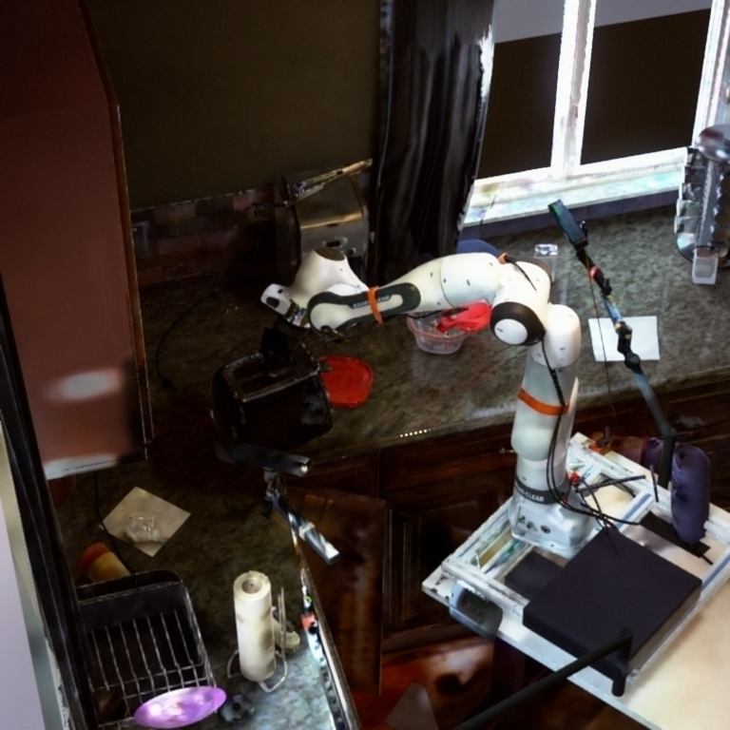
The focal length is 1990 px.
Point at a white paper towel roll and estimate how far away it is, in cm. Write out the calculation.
Location: (258, 607)
Endpoints: (236, 627), (272, 624)
Size in pixels = √((272 - 236)² + (627 - 624)²) = 36 px
Physical size ≈ 7.4 cm
Distance = focal length · physical size / size in pixels = 1990 · 7.4 / 36 = 409.1 cm
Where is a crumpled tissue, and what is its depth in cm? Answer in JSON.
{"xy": [147, 535], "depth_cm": 447.1}
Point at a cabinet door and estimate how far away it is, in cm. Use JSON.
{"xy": [120, 189], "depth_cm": 354.6}
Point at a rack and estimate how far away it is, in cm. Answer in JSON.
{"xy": [153, 680], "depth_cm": 419.7}
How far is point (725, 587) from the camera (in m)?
4.532
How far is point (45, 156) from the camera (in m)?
3.438
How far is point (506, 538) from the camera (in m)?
4.654
